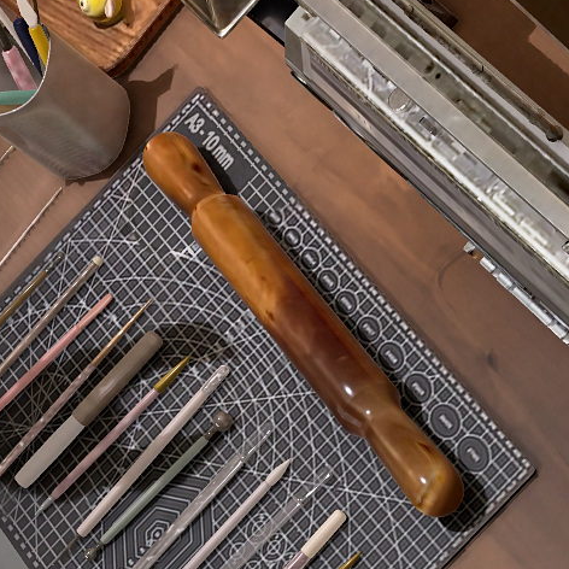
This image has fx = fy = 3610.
Input: How far is the spot at (99, 263) from where the picture was taken? Use meters. Just the number.
Output: 2.48
Input: Could you check if the wooden rolling pin at (396, 435) is closer to the camera than 1 metre?
Output: No.
Input: how far between the spot at (189, 93) and the wooden rolling pin at (396, 435)
Use meters. Just the number.
Output: 0.39
Input: How far does the camera sit from the spot at (142, 229)? Use meters. Just the number.
Output: 2.48
Input: Depth reading at the spot at (512, 212)? Use meters. Just the number.
Output: 2.10
